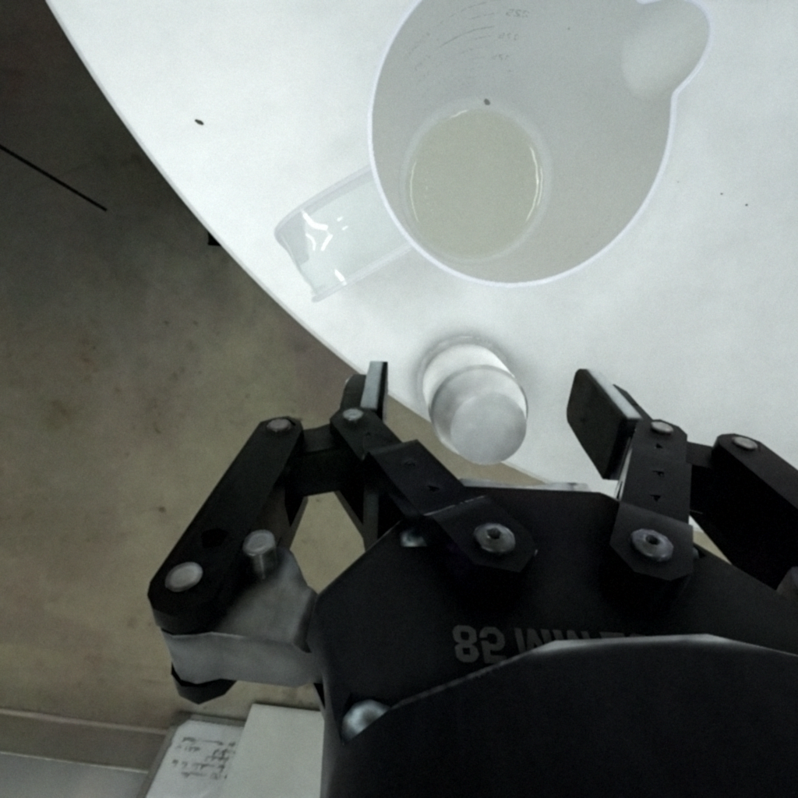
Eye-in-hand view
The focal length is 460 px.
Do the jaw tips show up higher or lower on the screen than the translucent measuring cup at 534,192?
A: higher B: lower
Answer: B
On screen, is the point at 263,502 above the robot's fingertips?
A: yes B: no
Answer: B
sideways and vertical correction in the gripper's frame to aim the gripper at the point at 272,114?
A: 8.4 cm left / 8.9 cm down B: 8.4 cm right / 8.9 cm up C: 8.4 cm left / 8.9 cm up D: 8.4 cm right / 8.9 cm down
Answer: C
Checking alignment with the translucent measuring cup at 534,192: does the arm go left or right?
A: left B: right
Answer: B
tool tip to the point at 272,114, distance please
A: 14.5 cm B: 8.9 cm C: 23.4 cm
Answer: A
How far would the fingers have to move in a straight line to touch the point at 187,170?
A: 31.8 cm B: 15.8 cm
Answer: B
